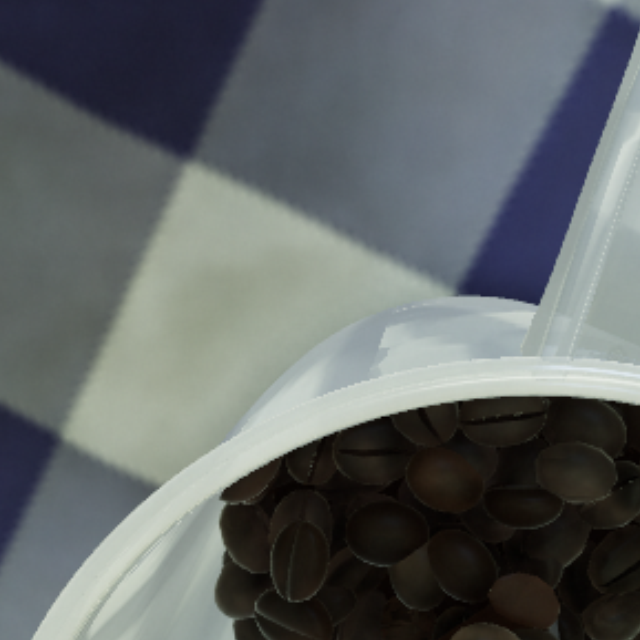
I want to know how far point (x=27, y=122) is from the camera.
Somewhere near 16.4 centimeters.
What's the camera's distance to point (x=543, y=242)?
Point (x=543, y=242) sits about 16.3 centimeters away.
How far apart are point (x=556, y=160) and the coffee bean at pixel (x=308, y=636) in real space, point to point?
About 7.2 centimeters apart.
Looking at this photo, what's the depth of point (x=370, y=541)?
The depth is 13.5 centimeters.
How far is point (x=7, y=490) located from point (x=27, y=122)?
roughly 5.3 centimeters
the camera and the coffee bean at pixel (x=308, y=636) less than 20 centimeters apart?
yes
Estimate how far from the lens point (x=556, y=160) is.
The depth is 16.1 centimeters.
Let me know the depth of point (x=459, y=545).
About 13.5 centimeters.
